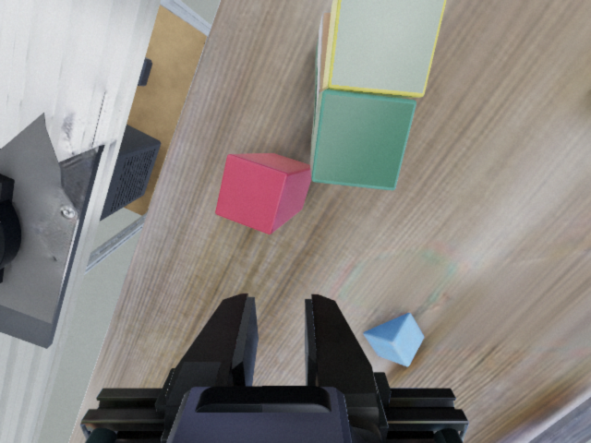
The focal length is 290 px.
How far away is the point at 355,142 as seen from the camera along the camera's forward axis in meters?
0.094

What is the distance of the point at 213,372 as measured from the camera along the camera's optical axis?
0.079m

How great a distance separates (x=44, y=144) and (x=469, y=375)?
36.0cm

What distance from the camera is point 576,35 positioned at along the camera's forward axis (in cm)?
15.7

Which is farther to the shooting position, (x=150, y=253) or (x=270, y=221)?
(x=150, y=253)

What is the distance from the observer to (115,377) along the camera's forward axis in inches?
10.50

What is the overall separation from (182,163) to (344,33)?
13.9cm

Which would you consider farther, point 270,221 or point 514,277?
point 514,277

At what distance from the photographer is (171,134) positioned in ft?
2.349

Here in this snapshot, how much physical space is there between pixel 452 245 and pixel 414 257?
0.090 ft

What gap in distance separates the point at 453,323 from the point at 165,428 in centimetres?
22.9

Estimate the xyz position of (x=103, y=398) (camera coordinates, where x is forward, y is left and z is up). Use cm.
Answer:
(8.1, 5.3, -4.9)

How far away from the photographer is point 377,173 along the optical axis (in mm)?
98

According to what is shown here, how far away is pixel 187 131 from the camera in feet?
0.595

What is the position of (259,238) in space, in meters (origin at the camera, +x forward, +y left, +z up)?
(0.209, 0.025, -0.012)

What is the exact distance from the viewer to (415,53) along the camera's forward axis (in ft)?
0.276

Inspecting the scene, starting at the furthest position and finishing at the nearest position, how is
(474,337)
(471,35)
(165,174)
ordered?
(474,337)
(165,174)
(471,35)
